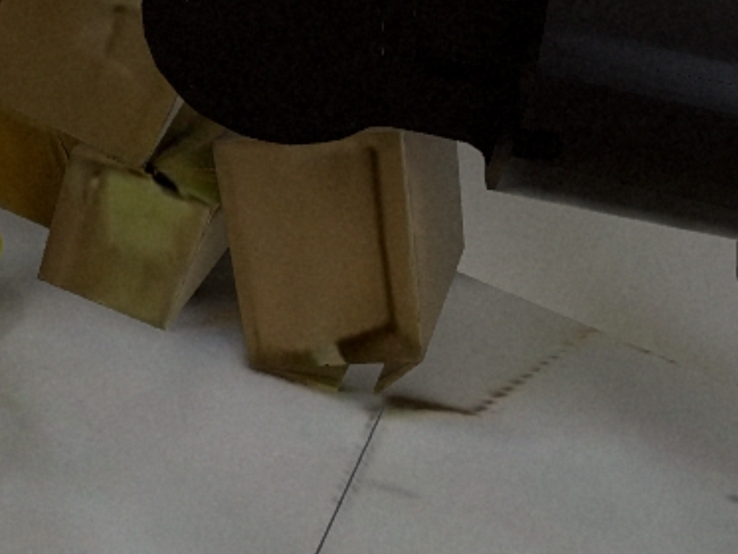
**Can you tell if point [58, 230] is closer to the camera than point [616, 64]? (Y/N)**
N

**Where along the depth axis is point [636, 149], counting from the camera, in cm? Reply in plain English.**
The depth is 34.2 centimeters.

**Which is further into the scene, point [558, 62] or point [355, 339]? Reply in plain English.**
The farther one is point [355, 339].

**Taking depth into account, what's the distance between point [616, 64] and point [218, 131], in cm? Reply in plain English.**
About 54.3 centimeters, straight-line.

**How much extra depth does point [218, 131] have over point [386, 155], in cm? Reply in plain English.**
Roughly 11.2 centimeters.

